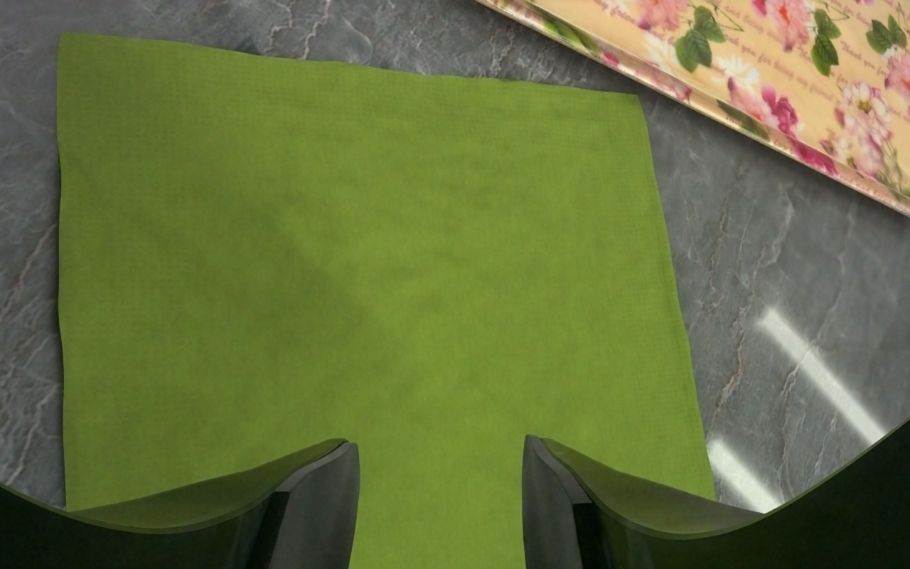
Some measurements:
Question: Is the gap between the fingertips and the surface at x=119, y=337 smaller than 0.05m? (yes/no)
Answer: No.

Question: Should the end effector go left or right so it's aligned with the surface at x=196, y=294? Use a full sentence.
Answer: From the hand's current position, the surface at x=196, y=294 is to the left.

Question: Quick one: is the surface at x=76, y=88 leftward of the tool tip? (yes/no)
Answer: Yes.

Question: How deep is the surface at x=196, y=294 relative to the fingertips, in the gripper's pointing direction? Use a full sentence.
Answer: Along where the gripper points, the separation between its tips and the surface at x=196, y=294 is 0.067m.

